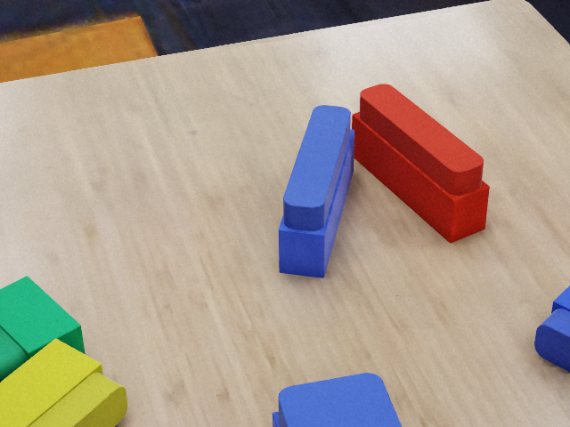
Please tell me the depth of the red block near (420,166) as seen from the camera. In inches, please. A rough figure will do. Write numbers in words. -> Thirty-six inches.
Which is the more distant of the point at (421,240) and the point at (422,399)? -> The point at (421,240).
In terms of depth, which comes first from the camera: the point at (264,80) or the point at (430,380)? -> The point at (430,380).
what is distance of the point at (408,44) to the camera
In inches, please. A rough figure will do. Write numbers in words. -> Forty-five inches.
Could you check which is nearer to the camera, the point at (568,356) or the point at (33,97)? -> The point at (568,356).
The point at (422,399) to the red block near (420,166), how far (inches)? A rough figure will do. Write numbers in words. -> Eight inches.
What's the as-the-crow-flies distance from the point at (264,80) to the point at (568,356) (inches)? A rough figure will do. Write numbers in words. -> Sixteen inches.
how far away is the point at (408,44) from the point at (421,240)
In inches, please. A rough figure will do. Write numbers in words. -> Eleven inches.
